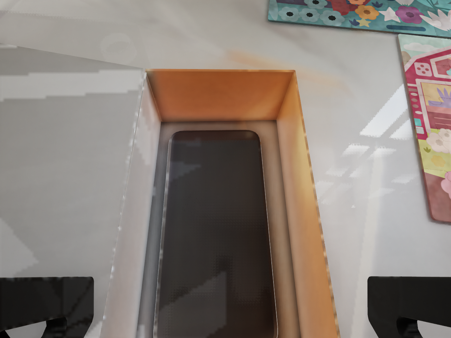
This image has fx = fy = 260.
[request] The point at <180, 152>: left or right of the hand?
[reply] Left.
[request] Tool tip moves 26 centimeters along its heading. Still short of the black phone at <228, 244> afterwards?
[reply] No.
[request] Tell me the horizontal and vertical moves to align the end effector with the point at <146, 2>. (Unit: cm)
[reply] Left 10.5 centimeters, up 26.4 centimeters.
